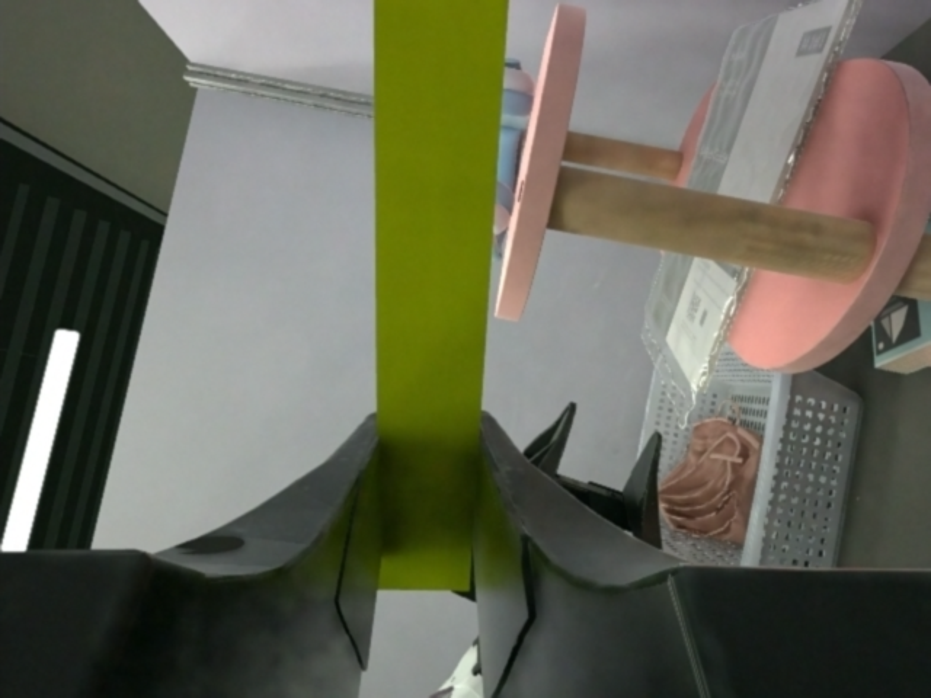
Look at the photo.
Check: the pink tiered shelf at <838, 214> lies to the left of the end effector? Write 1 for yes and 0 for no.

0

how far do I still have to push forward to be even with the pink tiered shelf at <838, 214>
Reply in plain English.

The pink tiered shelf at <838, 214> lies ahead of the gripper tips, along the gripper axis, by 16 centimetres.

